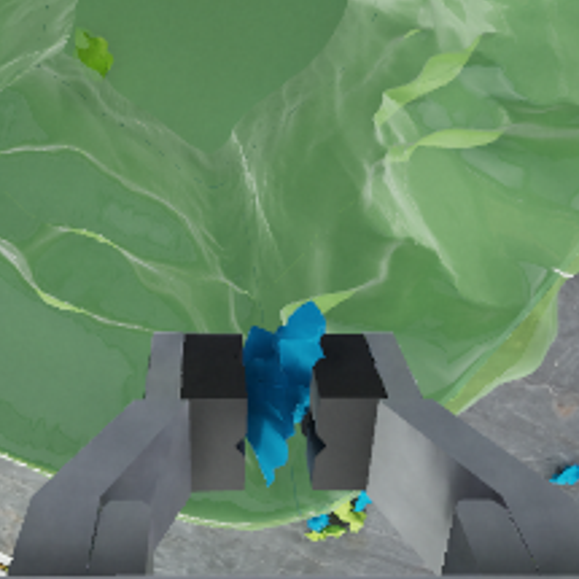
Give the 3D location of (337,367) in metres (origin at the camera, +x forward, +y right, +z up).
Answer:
(0.096, 0.006, -0.010)

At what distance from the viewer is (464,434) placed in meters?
0.086

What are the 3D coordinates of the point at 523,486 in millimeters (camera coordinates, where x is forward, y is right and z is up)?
(80, 25, -21)

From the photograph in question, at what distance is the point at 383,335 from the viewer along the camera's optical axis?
0.104 meters

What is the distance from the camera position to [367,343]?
0.334 ft

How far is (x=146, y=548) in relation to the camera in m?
0.068

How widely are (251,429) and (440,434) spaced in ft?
0.093

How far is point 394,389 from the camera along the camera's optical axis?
0.306 ft

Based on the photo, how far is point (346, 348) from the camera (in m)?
0.100

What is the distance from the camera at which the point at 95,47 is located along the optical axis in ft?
1.082

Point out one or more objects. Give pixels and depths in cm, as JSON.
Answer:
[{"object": "blue paper scrap", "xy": [284, 389], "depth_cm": 9.8}]

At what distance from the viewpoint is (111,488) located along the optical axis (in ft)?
0.242
